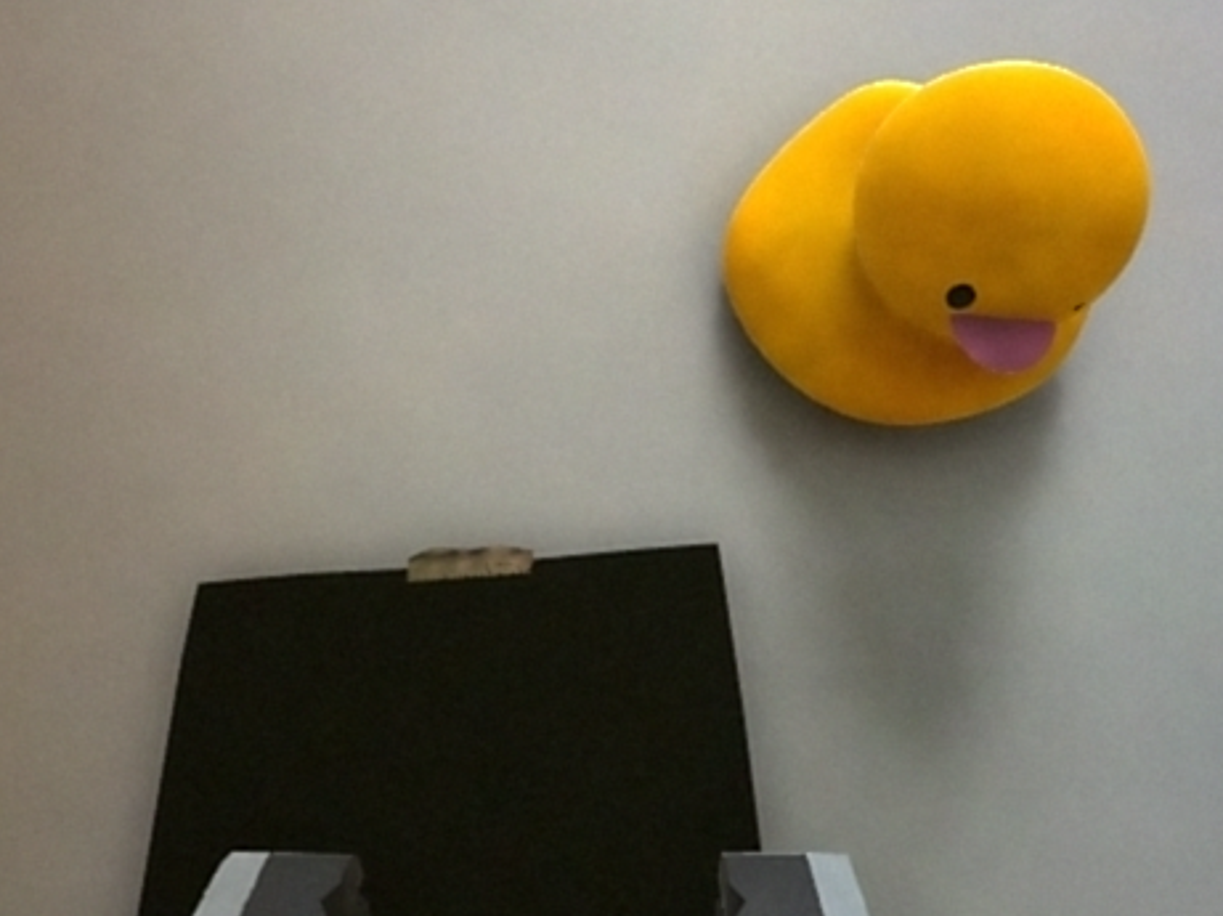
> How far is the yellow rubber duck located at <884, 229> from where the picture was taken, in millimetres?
122
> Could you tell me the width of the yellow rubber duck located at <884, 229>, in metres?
0.064
